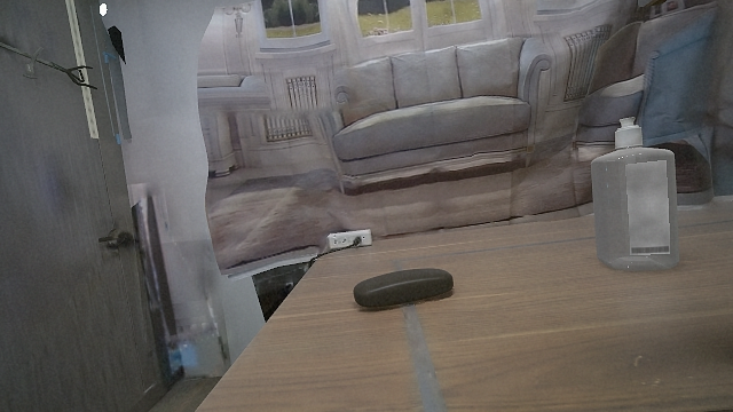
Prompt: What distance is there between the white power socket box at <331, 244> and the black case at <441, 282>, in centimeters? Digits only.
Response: 49.3

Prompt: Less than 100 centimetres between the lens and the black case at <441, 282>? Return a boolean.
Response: True

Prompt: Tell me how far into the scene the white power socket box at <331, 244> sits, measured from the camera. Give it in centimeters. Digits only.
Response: 85.4

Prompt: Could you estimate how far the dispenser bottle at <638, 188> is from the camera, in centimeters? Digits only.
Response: 41.3

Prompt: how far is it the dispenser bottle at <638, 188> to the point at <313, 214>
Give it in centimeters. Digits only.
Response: 76.3

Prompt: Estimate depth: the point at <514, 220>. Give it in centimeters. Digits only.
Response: 92.3

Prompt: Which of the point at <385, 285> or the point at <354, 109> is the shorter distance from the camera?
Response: point at <385, 285>

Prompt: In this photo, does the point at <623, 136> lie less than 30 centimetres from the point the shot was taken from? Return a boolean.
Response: False

